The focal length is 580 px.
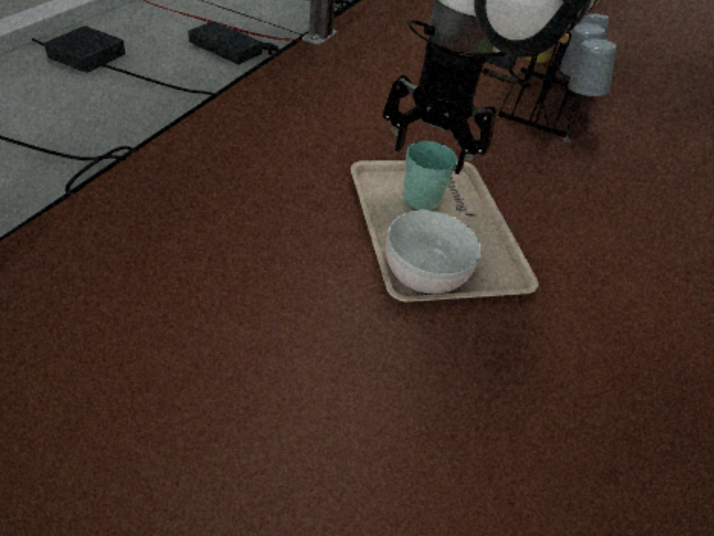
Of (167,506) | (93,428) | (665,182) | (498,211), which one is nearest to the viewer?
(167,506)

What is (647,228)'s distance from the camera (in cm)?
91.4

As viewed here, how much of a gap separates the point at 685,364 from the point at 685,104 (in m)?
0.792

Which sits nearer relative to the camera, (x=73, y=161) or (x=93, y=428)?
(x=93, y=428)

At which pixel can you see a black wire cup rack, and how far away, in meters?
[548,75], 1.029 meters

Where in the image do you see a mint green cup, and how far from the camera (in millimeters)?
(421,162), 873 millimeters

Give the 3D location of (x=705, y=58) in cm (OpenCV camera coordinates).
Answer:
(90.7, -54.3, 147.2)

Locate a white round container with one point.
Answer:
[434, 266]

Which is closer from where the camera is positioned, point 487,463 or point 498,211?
point 487,463

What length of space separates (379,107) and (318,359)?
0.587 m

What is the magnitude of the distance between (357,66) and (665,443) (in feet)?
2.918

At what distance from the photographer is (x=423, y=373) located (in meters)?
0.661

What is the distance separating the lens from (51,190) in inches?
32.18

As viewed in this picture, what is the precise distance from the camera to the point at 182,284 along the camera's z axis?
28.06 inches

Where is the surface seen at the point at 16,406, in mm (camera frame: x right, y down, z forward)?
(-331, 135, 577)

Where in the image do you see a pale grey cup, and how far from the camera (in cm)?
(598, 80), 100.6 cm

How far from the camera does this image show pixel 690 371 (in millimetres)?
710

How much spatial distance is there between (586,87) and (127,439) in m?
0.915

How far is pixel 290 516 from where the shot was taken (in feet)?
1.740

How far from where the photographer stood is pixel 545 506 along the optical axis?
564 millimetres

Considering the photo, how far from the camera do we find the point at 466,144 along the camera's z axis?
77.8 cm
